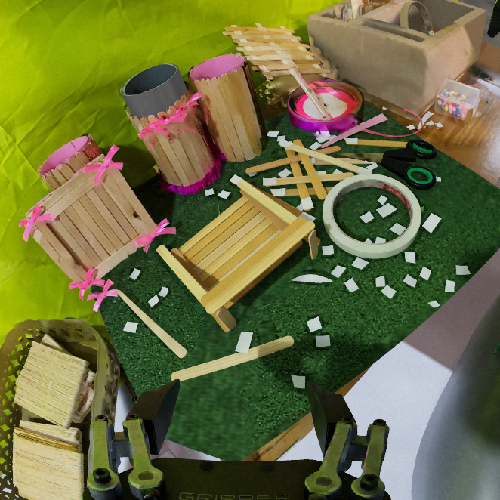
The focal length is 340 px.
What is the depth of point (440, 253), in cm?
27.5
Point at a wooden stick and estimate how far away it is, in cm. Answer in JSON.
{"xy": [266, 347], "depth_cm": 26.7}
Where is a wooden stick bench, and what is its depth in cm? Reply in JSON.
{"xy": [232, 236], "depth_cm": 33.4}
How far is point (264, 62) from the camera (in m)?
0.377
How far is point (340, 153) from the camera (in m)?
0.368
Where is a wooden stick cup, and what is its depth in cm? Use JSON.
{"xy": [182, 139], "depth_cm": 33.0}
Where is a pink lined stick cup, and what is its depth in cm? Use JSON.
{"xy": [220, 100], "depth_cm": 32.5}
